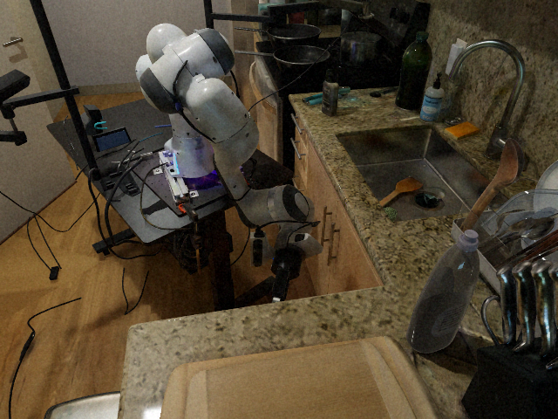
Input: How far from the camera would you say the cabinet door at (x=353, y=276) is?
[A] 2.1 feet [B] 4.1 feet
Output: B
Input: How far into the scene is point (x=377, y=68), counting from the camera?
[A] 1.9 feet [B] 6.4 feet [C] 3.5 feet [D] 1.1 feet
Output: B
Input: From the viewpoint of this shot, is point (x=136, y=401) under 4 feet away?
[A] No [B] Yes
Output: B
